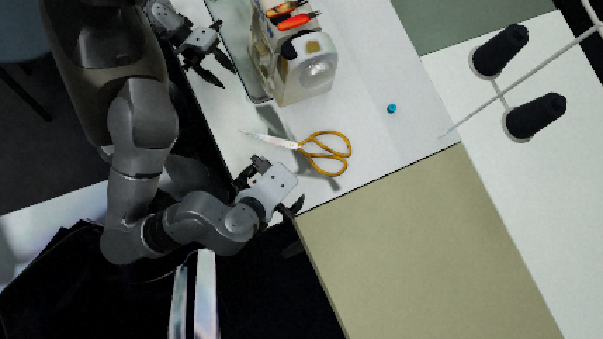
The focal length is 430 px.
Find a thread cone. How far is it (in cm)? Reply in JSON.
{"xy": [487, 52], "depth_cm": 81.3}
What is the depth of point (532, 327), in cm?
106.0
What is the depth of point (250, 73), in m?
1.01
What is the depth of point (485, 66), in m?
0.83
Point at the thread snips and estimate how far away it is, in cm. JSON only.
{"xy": [286, 10], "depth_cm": 80.7}
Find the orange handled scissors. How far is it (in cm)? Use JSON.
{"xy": [297, 145], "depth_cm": 99.4}
